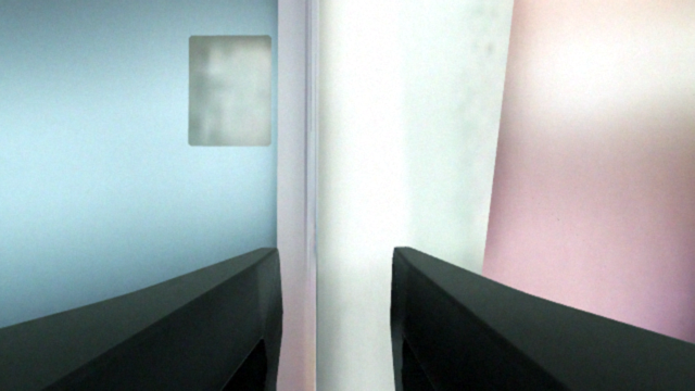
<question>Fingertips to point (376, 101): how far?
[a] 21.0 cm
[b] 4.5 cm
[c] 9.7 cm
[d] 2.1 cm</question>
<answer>[b] 4.5 cm</answer>
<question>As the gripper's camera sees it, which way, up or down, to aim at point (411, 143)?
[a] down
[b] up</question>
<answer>[b] up</answer>
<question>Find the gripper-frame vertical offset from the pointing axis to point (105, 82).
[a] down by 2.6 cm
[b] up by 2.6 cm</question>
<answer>[b] up by 2.6 cm</answer>
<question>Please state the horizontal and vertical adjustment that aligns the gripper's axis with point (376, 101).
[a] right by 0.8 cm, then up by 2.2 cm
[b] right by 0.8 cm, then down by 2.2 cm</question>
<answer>[a] right by 0.8 cm, then up by 2.2 cm</answer>
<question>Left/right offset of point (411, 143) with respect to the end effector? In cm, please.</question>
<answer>Right by 1.6 cm</answer>
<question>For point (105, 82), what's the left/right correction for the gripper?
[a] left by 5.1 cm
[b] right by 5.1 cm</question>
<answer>[a] left by 5.1 cm</answer>
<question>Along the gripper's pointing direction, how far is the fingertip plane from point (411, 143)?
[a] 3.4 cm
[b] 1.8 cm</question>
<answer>[a] 3.4 cm</answer>
